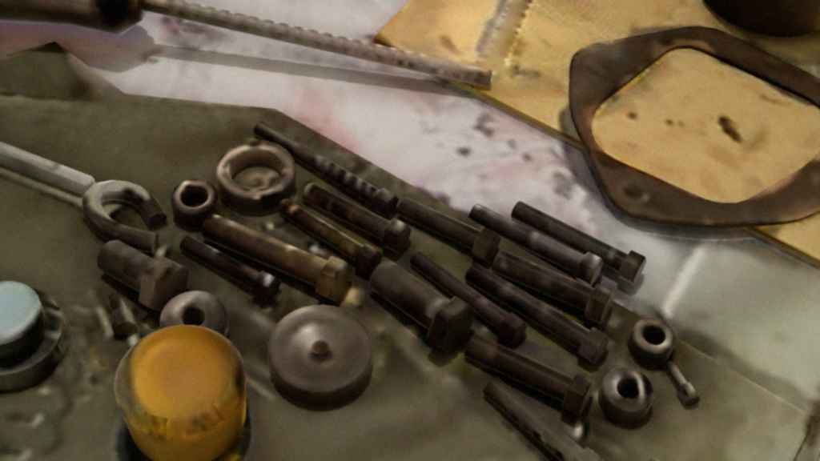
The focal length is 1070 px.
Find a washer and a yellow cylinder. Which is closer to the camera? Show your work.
Washer: pixel (650, 351), depth ≈ 29.0 cm
Yellow cylinder: pixel (182, 406), depth ≈ 25.4 cm
Comparison: 25.4 < 29.0
Closer: yellow cylinder
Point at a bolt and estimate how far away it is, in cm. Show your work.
Location: (456, 323)
Opposite edges: (373, 271), (467, 334)
Apparent size = √((467 − 373)² + (334 − 271)²) = 113 px
True size ≈ 3.2 cm
Depth = focal length × true size / apparent size = 1070 × 3.2 / 113 = 30.3 cm
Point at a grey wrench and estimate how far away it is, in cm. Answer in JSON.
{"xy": [126, 190], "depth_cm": 31.6}
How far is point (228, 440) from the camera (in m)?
0.269
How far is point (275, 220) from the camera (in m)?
0.319
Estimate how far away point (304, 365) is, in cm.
28.1
